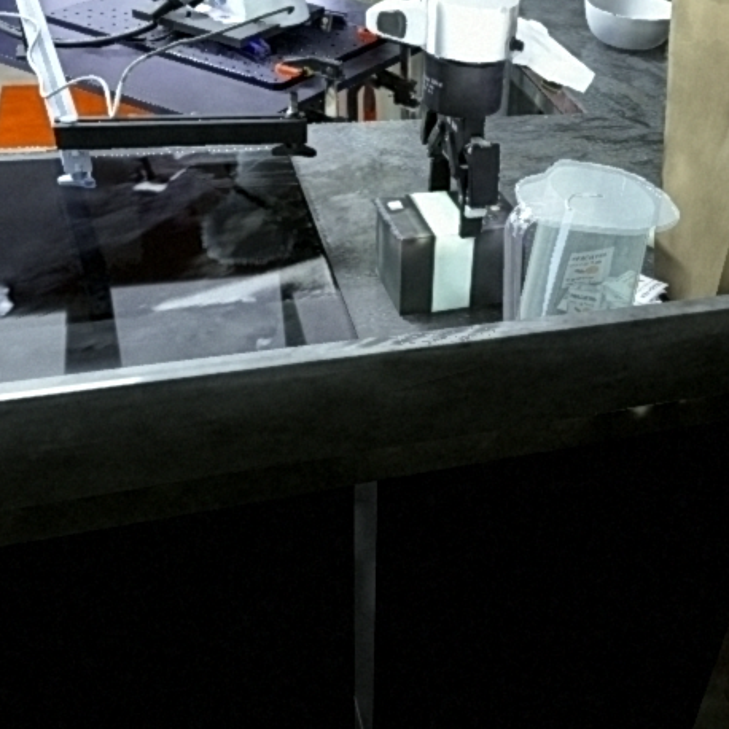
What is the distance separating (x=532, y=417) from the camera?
81.3 centimetres

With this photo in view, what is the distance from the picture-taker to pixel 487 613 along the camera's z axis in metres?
0.97

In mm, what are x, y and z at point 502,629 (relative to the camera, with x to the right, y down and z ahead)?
(145, 276, 989)

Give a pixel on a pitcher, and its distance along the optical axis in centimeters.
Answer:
(569, 207), 74.8 centimeters

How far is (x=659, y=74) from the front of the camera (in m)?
1.53

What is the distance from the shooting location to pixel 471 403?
78.7cm

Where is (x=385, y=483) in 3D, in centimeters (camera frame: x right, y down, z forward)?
(2.1, 10.1, 82.2)

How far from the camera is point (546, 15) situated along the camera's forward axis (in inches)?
69.47

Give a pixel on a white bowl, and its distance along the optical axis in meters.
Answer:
[639, 27], 1.563 meters

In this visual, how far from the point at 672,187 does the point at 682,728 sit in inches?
28.86

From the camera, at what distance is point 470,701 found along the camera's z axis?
3.454 feet

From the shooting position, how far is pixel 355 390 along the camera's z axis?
2.466ft

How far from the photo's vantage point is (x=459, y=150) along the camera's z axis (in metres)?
0.87
